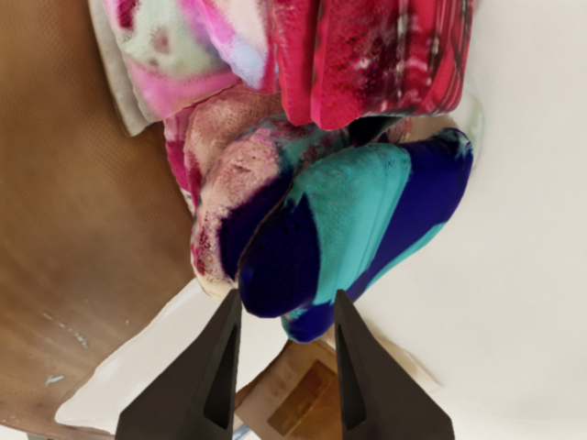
In camera coordinates, the surface at x=26, y=192 has a depth of 13.1 cm.
Measured from the camera, the closer of the surface at x=162, y=201 and the surface at x=359, y=413 is the surface at x=359, y=413.
The surface at x=186, y=38 has a depth from the camera of 11.0 cm.
The depth at the surface at x=149, y=16 is 9.1 cm.
From where the picture was taken, the surface at x=16, y=83 is about 9.5 cm away.
